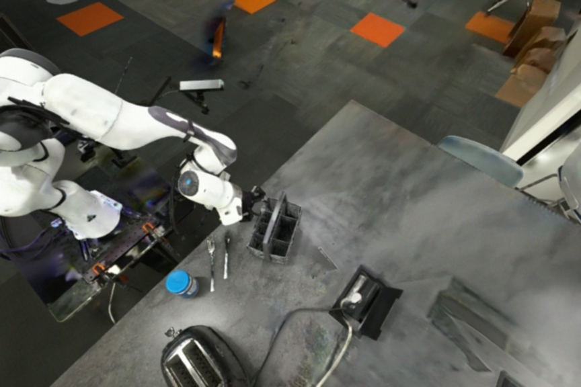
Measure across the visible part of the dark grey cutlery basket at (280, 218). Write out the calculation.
Actual span ~ 24.5 cm
Edges: (264, 259), (287, 201)
Span in pixels = sqrt((287 - 264)**2 + (259 - 201)**2) = 62 px
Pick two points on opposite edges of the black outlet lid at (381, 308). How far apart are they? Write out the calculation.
Actual span ~ 19.9 cm
Edges: (367, 337), (393, 287)
Span in pixels = sqrt((393 - 367)**2 + (337 - 287)**2) = 56 px
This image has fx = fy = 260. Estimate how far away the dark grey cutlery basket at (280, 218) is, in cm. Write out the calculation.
Depth = focal length * actual span / span in pixels = 260 * 24.5 / 62 = 102.7 cm
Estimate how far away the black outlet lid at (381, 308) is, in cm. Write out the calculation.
Depth = focal length * actual span / span in pixels = 260 * 19.9 / 56 = 92.4 cm
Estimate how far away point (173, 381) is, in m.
0.698
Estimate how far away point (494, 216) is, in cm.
119.0
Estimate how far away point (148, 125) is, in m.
0.606
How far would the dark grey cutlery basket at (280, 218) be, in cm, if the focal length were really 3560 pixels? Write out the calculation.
Depth = focal length * actual span / span in pixels = 3560 * 24.5 / 62 = 1406.8 cm
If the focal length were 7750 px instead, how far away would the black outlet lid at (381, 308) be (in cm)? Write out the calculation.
Depth = focal length * actual span / span in pixels = 7750 * 19.9 / 56 = 2754.0 cm
